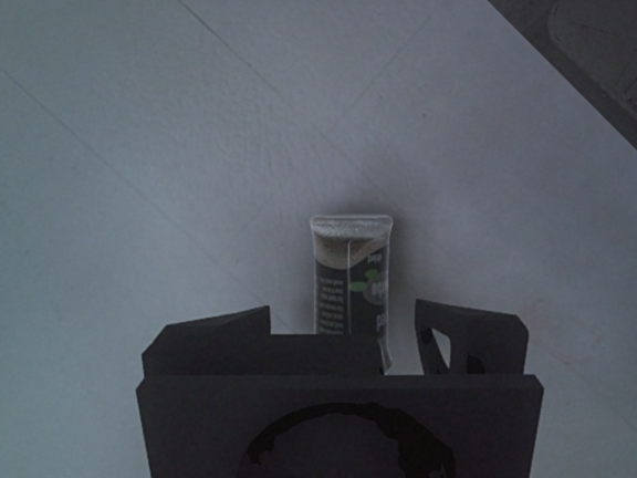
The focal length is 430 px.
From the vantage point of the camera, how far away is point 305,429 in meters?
0.101

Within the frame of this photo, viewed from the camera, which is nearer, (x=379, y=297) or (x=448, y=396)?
(x=448, y=396)

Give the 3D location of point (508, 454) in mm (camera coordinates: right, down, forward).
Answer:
(50, 57, 110)

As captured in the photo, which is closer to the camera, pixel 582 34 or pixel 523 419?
pixel 523 419

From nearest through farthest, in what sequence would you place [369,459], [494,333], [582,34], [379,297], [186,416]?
[369,459], [186,416], [494,333], [379,297], [582,34]

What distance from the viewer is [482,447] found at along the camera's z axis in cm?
11.0

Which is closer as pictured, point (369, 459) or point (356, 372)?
point (369, 459)

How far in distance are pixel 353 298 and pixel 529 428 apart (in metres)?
0.098

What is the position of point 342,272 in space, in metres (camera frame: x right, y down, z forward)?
(0.011, 0.016, 0.194)

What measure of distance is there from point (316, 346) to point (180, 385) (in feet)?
0.128

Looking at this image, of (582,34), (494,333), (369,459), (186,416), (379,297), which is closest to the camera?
(369,459)

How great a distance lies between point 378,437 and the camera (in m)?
0.097

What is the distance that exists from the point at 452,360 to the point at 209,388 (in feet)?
0.273

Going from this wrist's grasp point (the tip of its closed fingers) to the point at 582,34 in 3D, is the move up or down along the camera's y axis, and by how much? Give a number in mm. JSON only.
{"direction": "up", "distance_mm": 362}

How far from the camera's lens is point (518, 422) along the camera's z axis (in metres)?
0.107

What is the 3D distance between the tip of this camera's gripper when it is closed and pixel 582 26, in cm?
70.7

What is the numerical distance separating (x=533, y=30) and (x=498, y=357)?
2.511ft

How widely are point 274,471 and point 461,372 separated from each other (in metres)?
0.072

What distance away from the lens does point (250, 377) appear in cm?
11.2

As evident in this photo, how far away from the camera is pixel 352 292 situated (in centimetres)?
19.4

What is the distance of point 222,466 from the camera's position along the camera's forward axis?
0.378ft

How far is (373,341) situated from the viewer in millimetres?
129

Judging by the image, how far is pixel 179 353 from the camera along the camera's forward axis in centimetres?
12.8

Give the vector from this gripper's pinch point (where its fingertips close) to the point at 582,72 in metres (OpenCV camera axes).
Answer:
(0.416, -0.308, 0.455)

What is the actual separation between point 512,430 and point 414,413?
2.6 centimetres

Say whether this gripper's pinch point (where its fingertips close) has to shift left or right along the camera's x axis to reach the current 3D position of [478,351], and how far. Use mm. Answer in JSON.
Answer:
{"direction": "right", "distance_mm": 39}

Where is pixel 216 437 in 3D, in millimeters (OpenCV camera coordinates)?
(-26, 52, 113)
